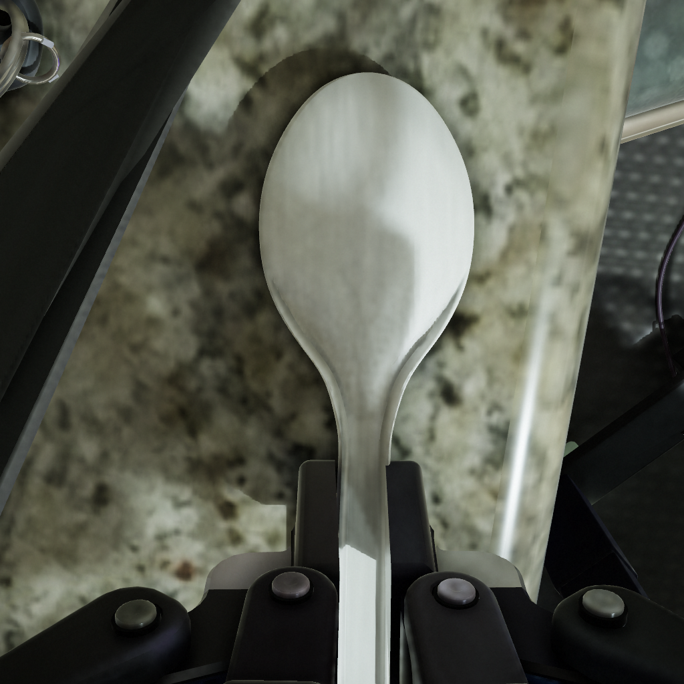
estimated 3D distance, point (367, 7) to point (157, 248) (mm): 57
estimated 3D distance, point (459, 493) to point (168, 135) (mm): 88
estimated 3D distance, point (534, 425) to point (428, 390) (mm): 22
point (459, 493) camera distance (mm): 162
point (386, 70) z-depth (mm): 144
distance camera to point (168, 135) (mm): 146
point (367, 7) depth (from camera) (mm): 141
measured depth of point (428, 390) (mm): 157
